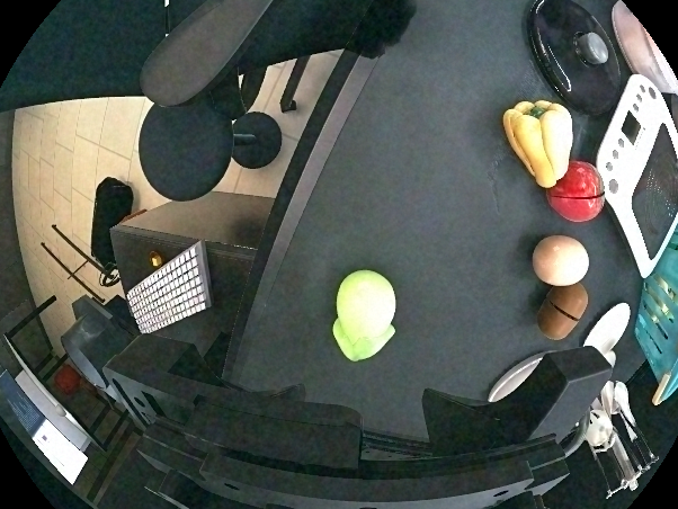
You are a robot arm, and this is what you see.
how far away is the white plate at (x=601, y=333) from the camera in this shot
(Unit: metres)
0.21 m
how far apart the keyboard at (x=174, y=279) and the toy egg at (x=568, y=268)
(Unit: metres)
0.68 m
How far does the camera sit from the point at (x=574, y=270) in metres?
0.15 m
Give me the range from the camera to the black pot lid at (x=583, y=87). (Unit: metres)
0.11 m
